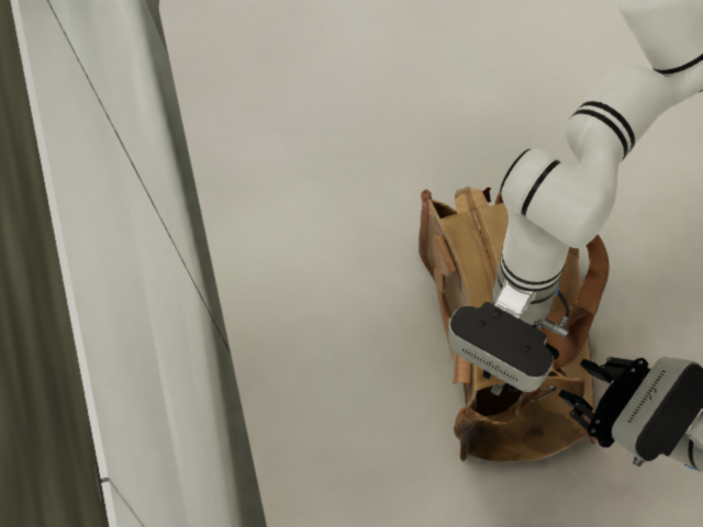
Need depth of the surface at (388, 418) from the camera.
About 2.95 meters
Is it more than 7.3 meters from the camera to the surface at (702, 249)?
No
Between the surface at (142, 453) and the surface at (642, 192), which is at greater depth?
The surface at (642, 192)
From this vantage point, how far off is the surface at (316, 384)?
About 2.97 meters
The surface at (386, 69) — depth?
About 3.05 meters
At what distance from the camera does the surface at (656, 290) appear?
About 2.97 meters
